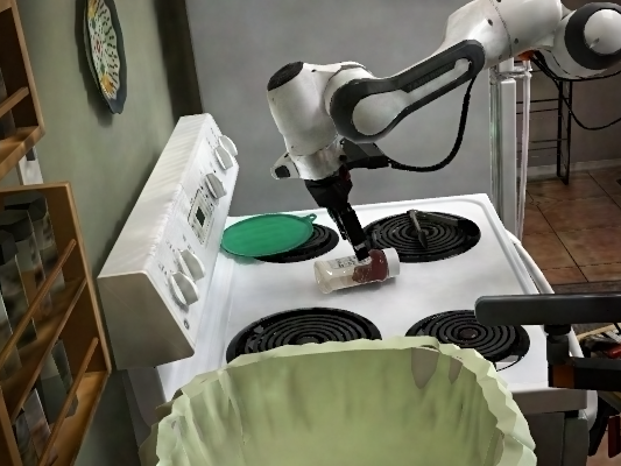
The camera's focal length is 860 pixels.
For this image, determine the depth of point [508, 35]. I need it in feet. Answer in JSON.
Answer:
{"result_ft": 4.4}
Compared to the decorative plate located at [101, 59], how much farther from the lens is point [277, 185] in feet? Answer in JSON.
Answer:
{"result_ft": 2.2}
If I'm looking through this camera, how far away is point [263, 83] in feet? Answer in JSON.
Answer:
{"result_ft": 6.5}
Please report the distance between the lens and point [169, 323]. I need it in feet. Answer in JSON.
Answer:
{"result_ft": 3.7}
From the camera, how far is the green disc located at [238, 242] in feet? Answer in JSON.
Answer:
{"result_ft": 5.7}
Compare point [221, 288] with point [458, 351]: which one is closer to the camera? Answer in JSON.
Answer:
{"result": "point [458, 351]"}
In the actual world, the tomato ketchup bottle located at [344, 267] is how far from the decorative plate located at [101, 59] in feet? Answer in JSON.
Answer:
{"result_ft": 1.8}
Looking at this photo, what's the depth of the tomato ketchup bottle located at [344, 267] in feet? Answer in JSON.
Answer:
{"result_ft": 5.0}
